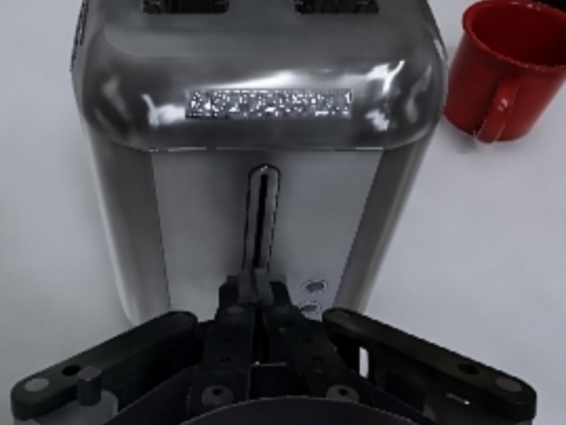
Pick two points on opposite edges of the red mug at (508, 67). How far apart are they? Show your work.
Physical size ≈ 8.5 cm
Endpoints: (464, 31), (551, 102)
Size in pixels = √((551 - 464)² + (102 - 31)²) = 112 px
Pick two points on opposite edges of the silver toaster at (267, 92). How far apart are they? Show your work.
Physical size ≈ 12.9 cm
Endpoints: (75, 97), (448, 88)
Size in pixels = √((448 - 75)² + (97 - 88)²) = 373 px
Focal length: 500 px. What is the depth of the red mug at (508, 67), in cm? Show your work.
Distance = focal length · physical size / size in pixels = 500 · 8.5 / 112 = 37.9 cm
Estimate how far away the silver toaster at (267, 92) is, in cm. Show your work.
Distance = focal length · physical size / size in pixels = 500 · 12.9 / 373 = 17.3 cm
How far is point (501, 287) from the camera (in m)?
0.321
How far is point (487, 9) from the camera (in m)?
0.396
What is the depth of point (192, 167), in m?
0.175
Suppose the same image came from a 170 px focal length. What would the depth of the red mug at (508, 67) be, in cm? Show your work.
Distance = focal length · physical size / size in pixels = 170 · 8.5 / 112 = 12.9 cm
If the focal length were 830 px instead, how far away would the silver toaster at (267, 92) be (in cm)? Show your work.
Distance = focal length · physical size / size in pixels = 830 · 12.9 / 373 = 28.7 cm
